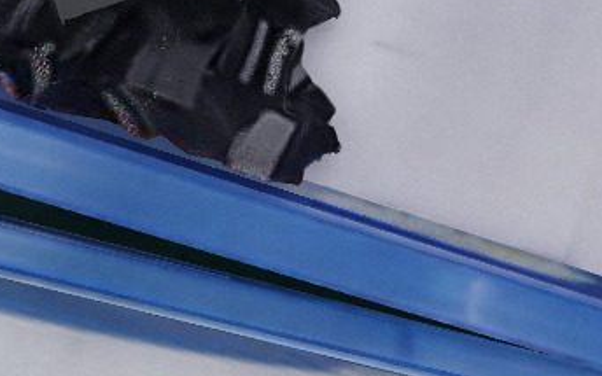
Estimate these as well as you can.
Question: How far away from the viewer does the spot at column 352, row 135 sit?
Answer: 24.6 cm or so.

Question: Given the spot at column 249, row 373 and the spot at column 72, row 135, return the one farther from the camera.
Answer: The spot at column 249, row 373, by depth.

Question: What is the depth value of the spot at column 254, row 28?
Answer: Looks like 22.3 cm.

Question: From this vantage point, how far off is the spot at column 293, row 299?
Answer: The depth is 21.0 cm.

